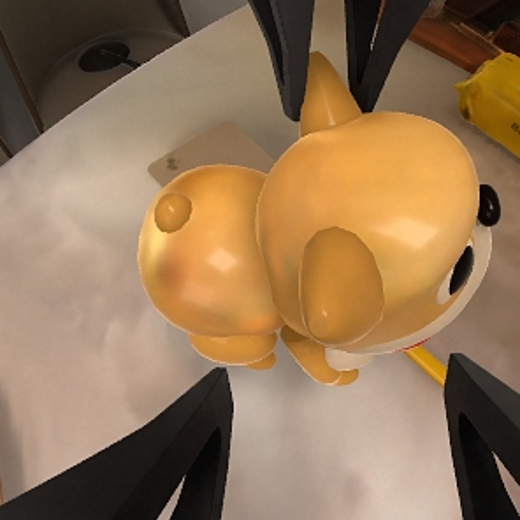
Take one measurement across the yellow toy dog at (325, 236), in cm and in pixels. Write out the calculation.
True size ≈ 13.2 cm
Opposite edges: (199, 353), (444, 128)
Size in pixels = √((444 - 199)² + (353 - 128)²) = 333 px
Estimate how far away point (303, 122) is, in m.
0.181
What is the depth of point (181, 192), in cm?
18.4
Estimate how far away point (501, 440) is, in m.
0.071
